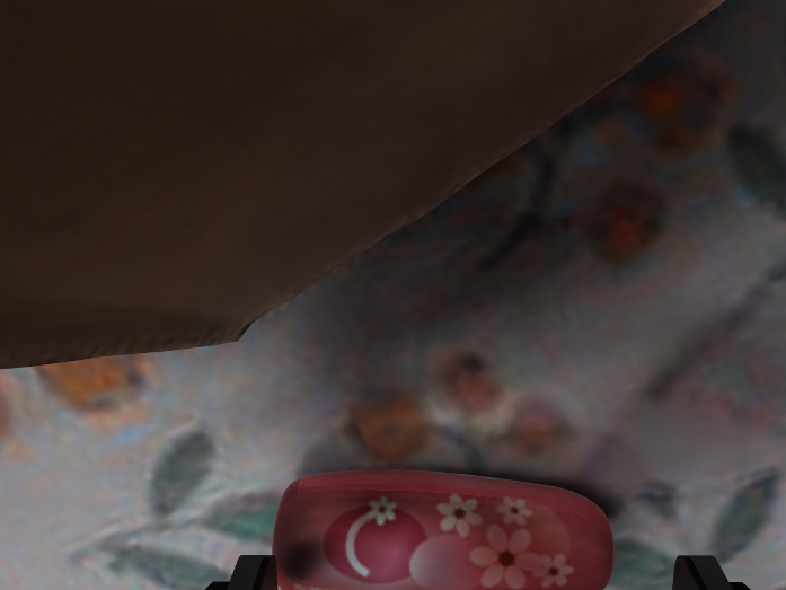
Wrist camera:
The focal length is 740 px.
So if I just push forward from here, do I pass within 4 cm of the surface at (735, 252)? True or false?
false
So if I just push forward from here, do I pass within 4 cm of the surface at (124, 494)? True or false?
false
Where's the surface at (739, 49) relative to the claw, left or right?
right
